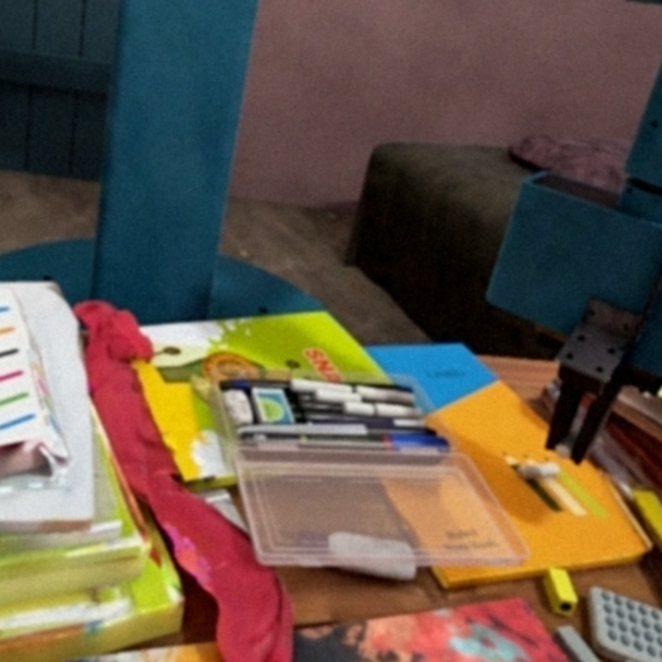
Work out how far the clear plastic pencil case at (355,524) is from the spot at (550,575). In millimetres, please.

The distance is about 123 mm.

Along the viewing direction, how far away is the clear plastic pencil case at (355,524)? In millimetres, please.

Roughly 469 mm.

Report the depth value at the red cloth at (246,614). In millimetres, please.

The camera is 399 mm from the red cloth at (246,614).

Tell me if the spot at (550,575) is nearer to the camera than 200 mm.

no

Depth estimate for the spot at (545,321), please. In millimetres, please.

The spot at (545,321) sits about 496 mm away.

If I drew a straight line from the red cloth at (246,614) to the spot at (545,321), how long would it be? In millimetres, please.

~247 mm

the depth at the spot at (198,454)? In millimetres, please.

It's about 506 mm away.

